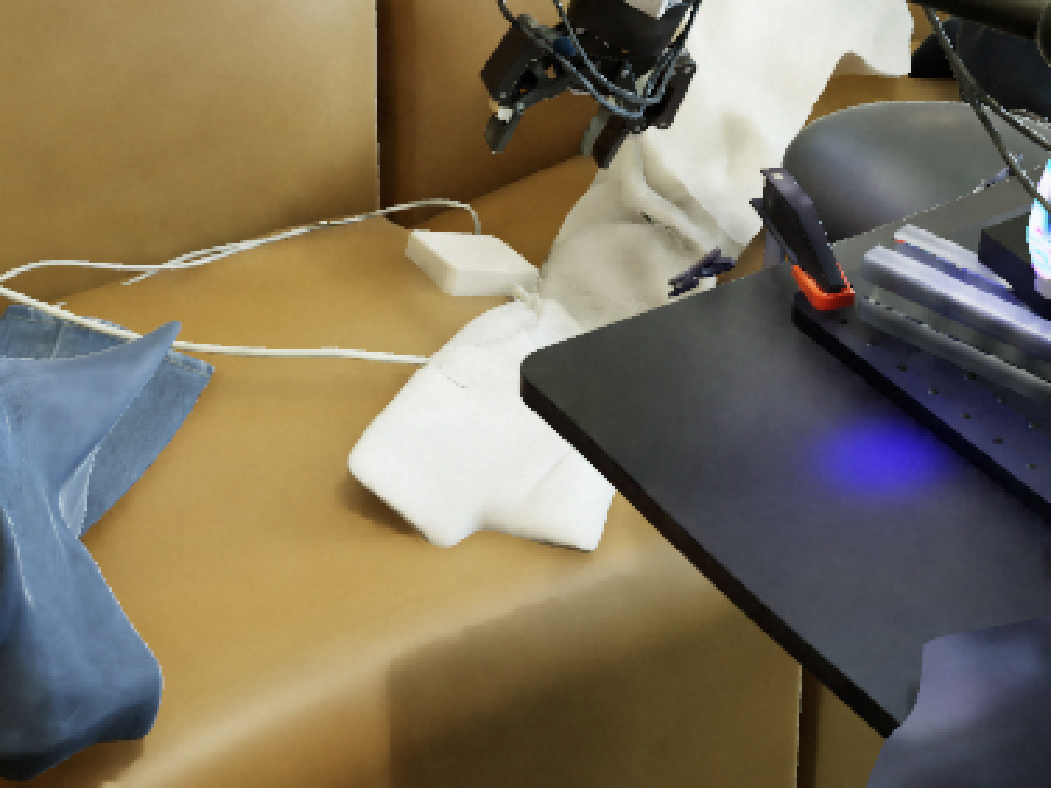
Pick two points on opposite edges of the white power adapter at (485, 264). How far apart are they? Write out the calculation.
Physical size: about 8.2 cm
Edges: (417, 264), (530, 264)
Size in pixels = 530 - 417 = 113 px
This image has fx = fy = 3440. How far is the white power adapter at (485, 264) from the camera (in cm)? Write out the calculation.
Depth = focal length * physical size / size in pixels = 3440 * 8.2 / 113 = 249.6 cm
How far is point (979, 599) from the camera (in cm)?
173.1
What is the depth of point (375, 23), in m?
2.563
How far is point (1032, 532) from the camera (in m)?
1.775
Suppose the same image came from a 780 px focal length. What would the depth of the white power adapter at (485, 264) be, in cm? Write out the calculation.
Depth = focal length * physical size / size in pixels = 780 * 8.2 / 113 = 56.6 cm
